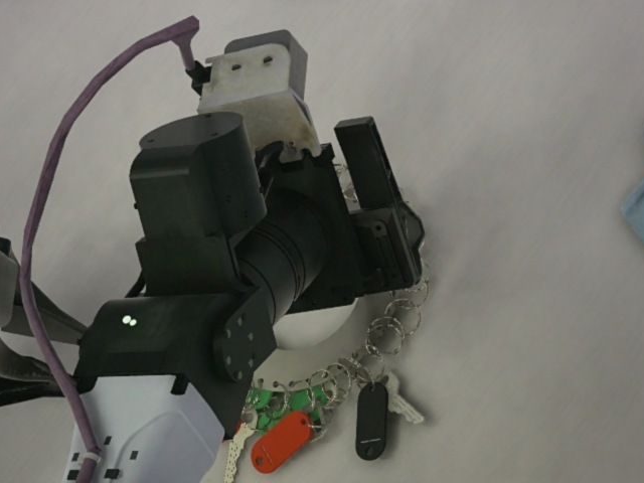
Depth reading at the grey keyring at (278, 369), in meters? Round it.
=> 1.5
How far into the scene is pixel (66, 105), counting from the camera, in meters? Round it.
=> 1.7
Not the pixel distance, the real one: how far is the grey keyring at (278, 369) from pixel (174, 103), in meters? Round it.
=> 0.2
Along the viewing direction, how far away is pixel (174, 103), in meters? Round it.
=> 1.6
